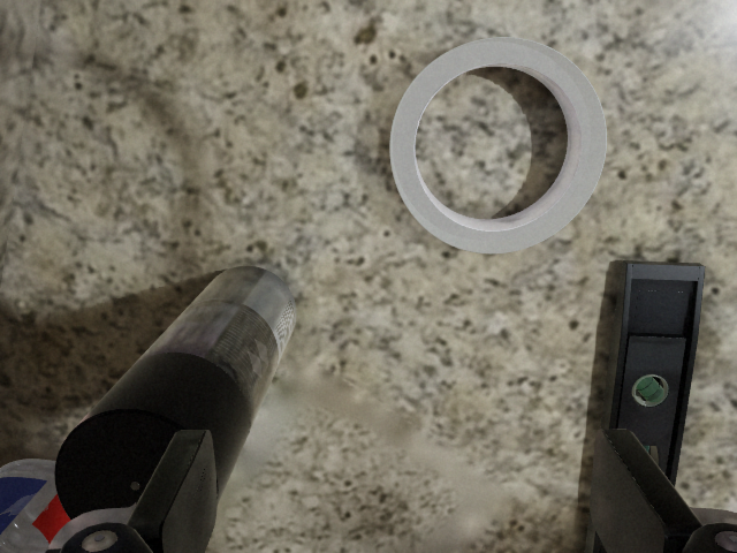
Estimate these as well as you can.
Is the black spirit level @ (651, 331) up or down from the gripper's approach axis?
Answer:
Down
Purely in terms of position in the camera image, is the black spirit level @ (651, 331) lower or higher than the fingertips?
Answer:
Higher
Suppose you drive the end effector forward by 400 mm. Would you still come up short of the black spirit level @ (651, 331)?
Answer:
No
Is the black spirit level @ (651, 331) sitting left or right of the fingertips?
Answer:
Right
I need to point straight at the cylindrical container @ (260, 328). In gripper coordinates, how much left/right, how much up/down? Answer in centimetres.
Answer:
Left by 5.4 cm, then down by 2.4 cm
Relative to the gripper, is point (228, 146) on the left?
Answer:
Yes
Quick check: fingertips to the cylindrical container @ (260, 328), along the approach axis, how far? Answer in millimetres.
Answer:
150 mm
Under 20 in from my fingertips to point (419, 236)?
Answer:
Yes
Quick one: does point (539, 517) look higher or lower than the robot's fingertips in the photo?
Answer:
Lower
